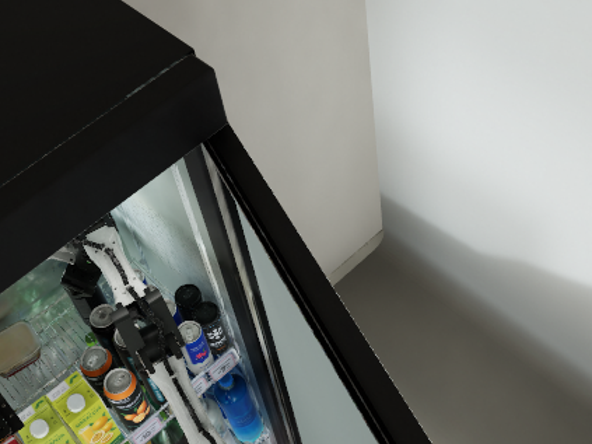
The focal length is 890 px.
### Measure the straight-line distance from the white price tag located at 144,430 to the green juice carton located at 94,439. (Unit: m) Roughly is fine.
0.1

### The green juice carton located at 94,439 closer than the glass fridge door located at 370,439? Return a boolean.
False

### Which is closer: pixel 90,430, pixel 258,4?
pixel 90,430

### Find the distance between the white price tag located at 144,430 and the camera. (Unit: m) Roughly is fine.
1.7

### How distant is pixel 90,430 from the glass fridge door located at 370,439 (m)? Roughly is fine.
0.7

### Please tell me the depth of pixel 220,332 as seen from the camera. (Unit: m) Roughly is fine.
1.8

